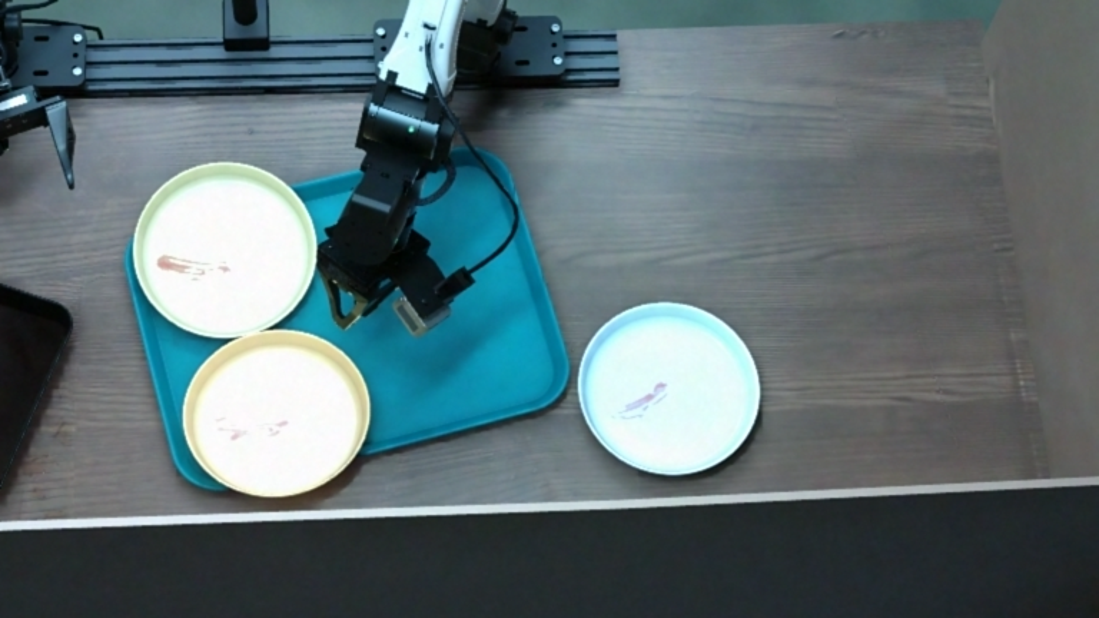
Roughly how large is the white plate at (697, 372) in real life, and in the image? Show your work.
True size ≈ 18.5 cm
Opposite edges: (578, 389), (759, 389)
Size in pixels = 759 - 578 = 181 px
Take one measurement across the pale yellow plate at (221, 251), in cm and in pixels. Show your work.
True size ≈ 18.0 cm
Opposite edges: (224, 163), (224, 337)
Size in pixels = 337 - 163 = 174 px
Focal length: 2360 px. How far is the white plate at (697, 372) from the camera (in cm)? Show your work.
Depth = focal length × true size / size in pixels = 2360 × 18.5 / 181 = 241.2 cm
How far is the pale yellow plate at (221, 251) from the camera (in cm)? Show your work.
Depth = focal length × true size / size in pixels = 2360 × 18.0 / 174 = 244.1 cm
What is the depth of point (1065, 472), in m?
2.357
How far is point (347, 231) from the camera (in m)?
2.145
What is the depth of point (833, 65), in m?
2.562
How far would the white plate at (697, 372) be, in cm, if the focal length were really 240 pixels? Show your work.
Depth = focal length × true size / size in pixels = 240 × 18.5 / 181 = 24.5 cm
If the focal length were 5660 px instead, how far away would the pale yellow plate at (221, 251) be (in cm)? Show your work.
Depth = focal length × true size / size in pixels = 5660 × 18.0 / 174 = 585.5 cm
